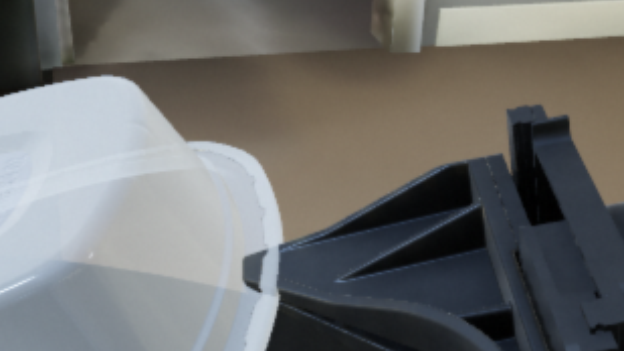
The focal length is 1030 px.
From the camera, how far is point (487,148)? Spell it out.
Two hundred twelve centimetres.
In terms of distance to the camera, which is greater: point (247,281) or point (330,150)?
Point (330,150).
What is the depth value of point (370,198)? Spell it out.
One hundred ninety-four centimetres.
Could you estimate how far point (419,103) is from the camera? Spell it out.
Two hundred twenty-six centimetres.
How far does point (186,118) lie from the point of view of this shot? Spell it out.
Two hundred sixteen centimetres.
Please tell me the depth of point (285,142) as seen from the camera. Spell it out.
Two hundred ten centimetres.
